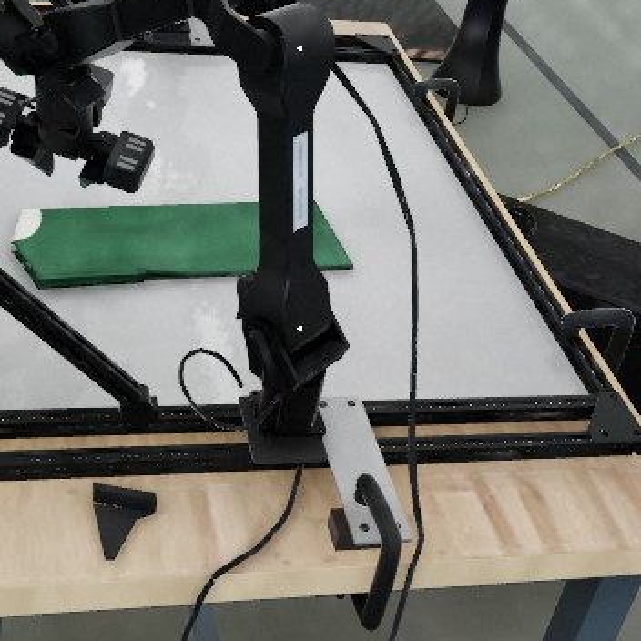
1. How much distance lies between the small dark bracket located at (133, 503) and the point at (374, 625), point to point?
approx. 0.242m
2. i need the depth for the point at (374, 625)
approx. 1.082m
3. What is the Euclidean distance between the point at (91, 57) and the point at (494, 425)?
approx. 0.557m
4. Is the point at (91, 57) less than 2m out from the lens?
yes
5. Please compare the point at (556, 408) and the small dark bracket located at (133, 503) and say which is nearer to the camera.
the small dark bracket located at (133, 503)
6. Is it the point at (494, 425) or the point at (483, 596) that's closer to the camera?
the point at (494, 425)
